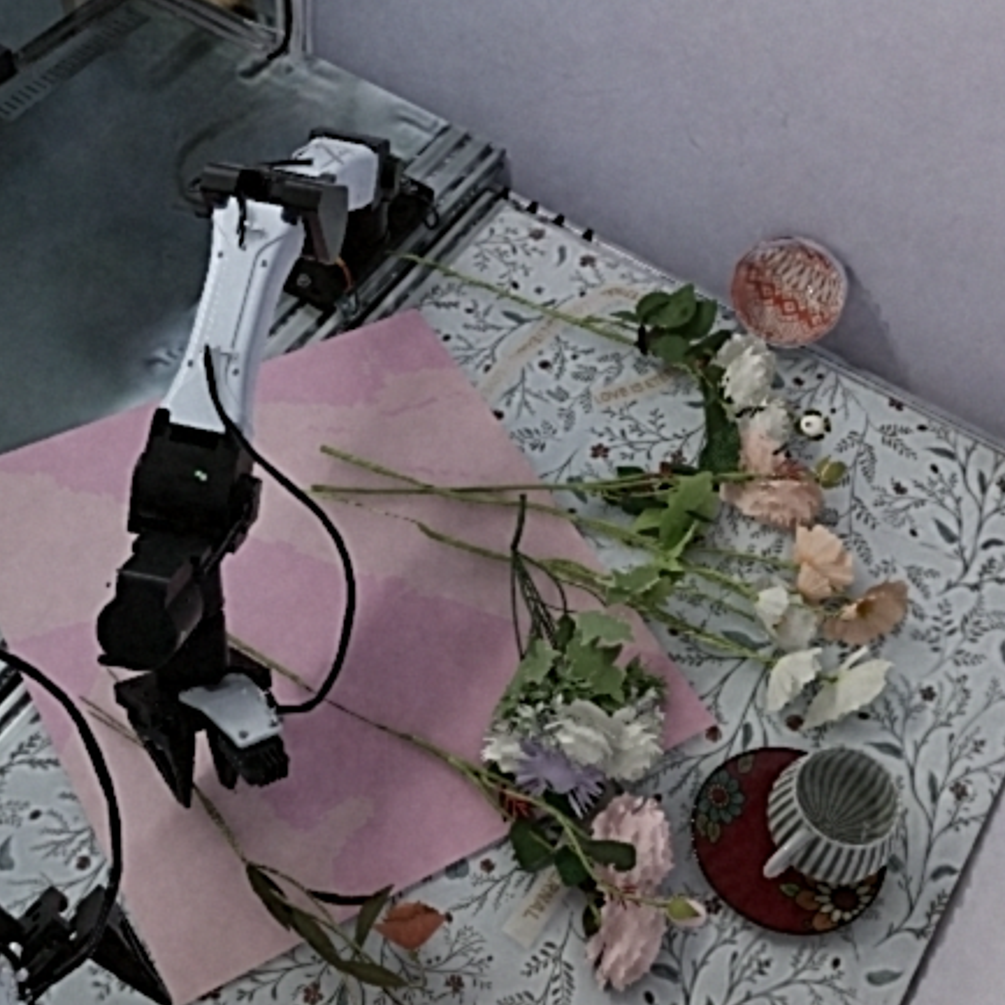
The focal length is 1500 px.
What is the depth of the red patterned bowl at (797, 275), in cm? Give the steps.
Physical size ≈ 11.4 cm
Edge pixels: (748, 250), (828, 330)
Size in pixels = √((828 - 748)² + (330 - 250)²) = 113 px
Distance = focal length × physical size / size in pixels = 1500 × 11.4 / 113 = 151.3 cm
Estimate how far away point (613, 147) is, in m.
1.581
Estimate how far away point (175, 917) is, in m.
1.137
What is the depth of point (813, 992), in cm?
115.6
